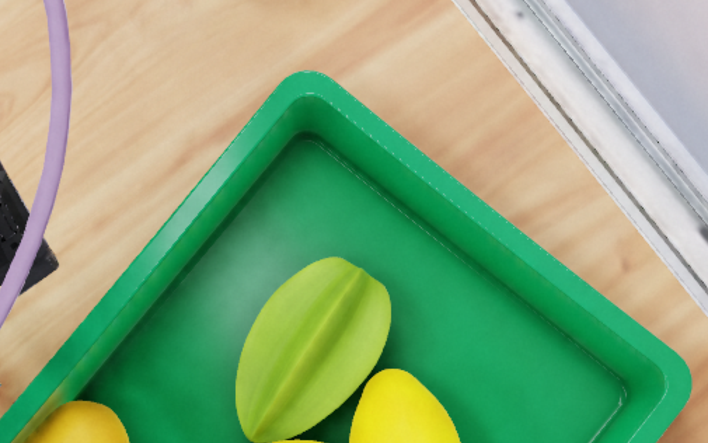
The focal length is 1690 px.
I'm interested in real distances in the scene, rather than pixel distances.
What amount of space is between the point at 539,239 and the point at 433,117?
8.4cm

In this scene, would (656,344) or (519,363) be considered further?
(519,363)

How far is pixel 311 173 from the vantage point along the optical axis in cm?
87.0

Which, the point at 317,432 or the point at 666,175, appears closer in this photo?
the point at 317,432

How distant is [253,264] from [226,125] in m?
0.075

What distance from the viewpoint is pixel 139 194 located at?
866 mm

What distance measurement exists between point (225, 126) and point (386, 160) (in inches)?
3.86

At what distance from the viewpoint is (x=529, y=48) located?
94.0 centimetres

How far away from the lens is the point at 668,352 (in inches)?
31.60

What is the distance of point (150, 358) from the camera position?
0.848 metres

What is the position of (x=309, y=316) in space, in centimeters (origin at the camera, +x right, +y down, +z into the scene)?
(-2.2, 4.6, 81.8)

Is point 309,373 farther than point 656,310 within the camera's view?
No

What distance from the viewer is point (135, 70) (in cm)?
87.8

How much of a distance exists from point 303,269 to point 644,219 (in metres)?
0.215

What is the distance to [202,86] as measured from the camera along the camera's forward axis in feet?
2.881

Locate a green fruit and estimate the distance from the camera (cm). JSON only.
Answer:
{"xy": [302, 373], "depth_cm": 80.6}

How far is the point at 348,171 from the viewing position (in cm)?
87.1

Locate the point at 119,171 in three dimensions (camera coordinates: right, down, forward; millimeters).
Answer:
(-121, -26, 868)
